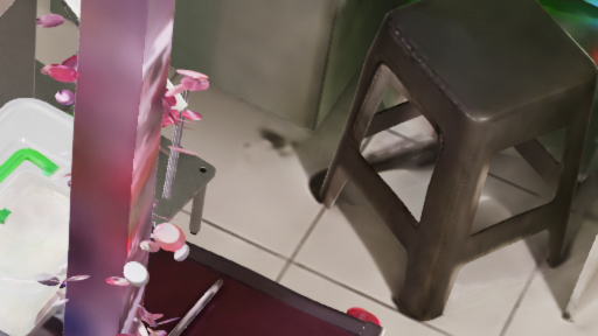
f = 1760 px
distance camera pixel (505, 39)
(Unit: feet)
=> 9.7 ft.
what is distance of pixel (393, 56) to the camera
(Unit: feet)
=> 9.7 ft.
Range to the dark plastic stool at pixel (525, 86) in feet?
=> 9.5 ft.
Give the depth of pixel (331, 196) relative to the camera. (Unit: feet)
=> 10.7 ft.
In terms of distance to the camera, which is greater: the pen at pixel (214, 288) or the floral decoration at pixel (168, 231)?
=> The pen.
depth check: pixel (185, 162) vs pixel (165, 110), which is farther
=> Pixel (185, 162).
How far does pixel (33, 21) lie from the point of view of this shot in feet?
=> 8.4 ft.
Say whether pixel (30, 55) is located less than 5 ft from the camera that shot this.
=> No.
